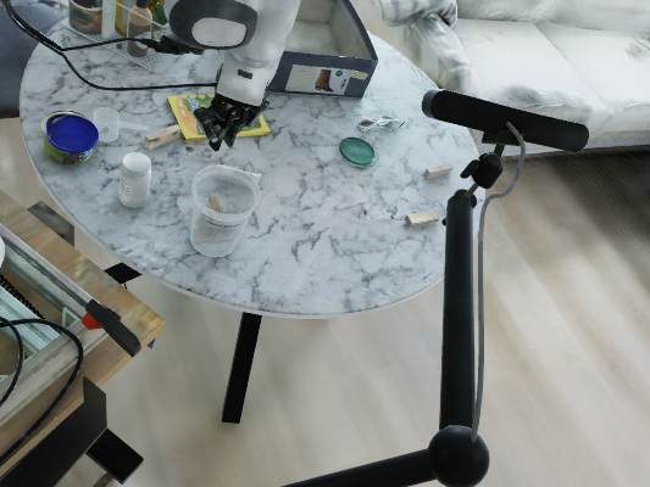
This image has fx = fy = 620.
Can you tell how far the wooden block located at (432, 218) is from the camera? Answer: About 53.0 inches.
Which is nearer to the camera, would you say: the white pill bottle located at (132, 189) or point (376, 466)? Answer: Point (376, 466).
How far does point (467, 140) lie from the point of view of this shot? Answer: About 62.6 inches.
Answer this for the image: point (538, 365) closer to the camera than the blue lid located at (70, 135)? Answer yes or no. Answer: No.
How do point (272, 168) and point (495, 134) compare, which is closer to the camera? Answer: Point (495, 134).
